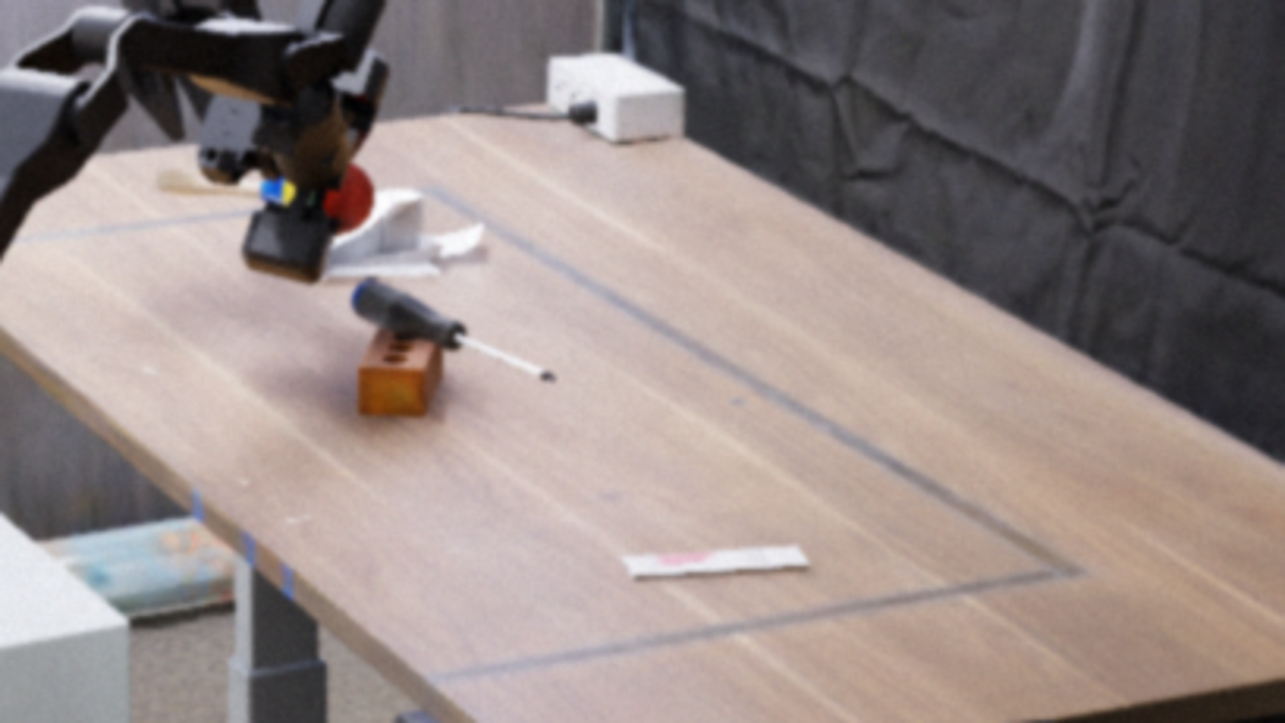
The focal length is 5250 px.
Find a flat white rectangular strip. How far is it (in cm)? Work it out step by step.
Position in the image: (673, 564)
Endpoints: (625, 569), (804, 557)
Size in pixels = sqrt((804 - 625)^2 + (569 - 557)^2) = 179 px
Actual size: about 12.6 cm
Depth = focal length * actual size / size in pixels = 5250 * 12.6 / 179 = 369.6 cm
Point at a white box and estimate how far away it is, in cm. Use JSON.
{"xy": [611, 114], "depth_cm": 460.7}
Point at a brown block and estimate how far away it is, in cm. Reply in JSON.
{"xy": [388, 378], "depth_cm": 389.2}
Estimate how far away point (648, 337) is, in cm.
408.6
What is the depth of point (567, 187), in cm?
448.9
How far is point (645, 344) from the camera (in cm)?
407.1
